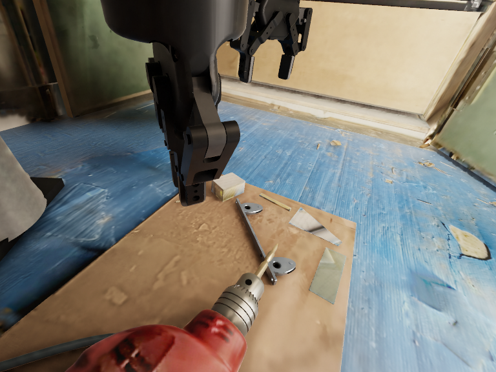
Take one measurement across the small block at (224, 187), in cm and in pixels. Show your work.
Real size: about 4.9 cm
Edges: (213, 193), (243, 179)
Apparent size = sqrt((243 - 213)^2 + (193 - 179)^2) = 33 px
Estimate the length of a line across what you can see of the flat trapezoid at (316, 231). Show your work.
Real size: about 6.1 cm
Edges: (294, 215), (333, 244)
Apparent size = sqrt((333 - 294)^2 + (244 - 215)^2) = 49 px
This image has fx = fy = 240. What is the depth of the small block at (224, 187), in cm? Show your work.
Distance from the camera = focal length * real size / apparent size = 240 * 4.9 / 33 = 35.6 cm
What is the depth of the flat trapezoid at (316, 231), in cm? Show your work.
Distance from the camera = focal length * real size / apparent size = 240 * 6.1 / 49 = 29.9 cm
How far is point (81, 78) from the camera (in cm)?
58.0
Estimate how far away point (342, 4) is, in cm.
66.7
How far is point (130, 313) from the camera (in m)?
0.208
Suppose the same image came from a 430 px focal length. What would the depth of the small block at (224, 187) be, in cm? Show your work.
Distance from the camera = focal length * real size / apparent size = 430 * 4.9 / 33 = 63.8 cm
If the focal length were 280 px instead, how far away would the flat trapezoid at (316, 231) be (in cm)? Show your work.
Distance from the camera = focal length * real size / apparent size = 280 * 6.1 / 49 = 34.9 cm
